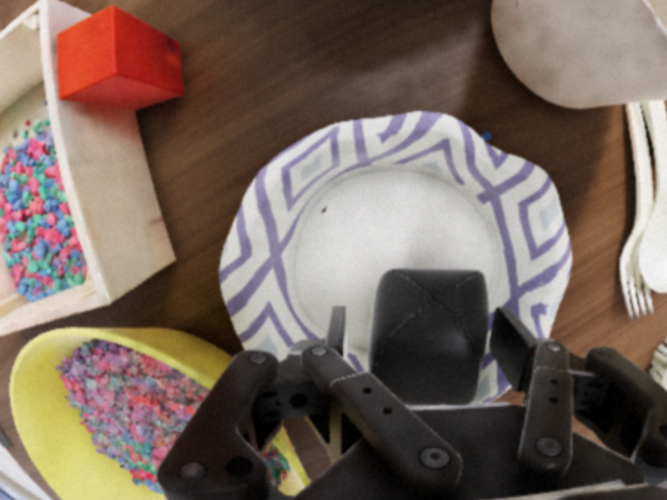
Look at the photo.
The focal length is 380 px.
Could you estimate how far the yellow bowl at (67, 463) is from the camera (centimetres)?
The yellow bowl at (67, 463) sits about 17 centimetres away.
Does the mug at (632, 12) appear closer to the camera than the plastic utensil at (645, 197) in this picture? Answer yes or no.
Yes.
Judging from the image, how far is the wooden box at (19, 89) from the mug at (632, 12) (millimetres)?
Roughly 275 millimetres in a straight line.
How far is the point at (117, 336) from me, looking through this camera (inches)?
5 inches, roughly.
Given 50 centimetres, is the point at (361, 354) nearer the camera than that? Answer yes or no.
Yes.
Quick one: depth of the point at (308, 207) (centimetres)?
Roughly 17 centimetres.
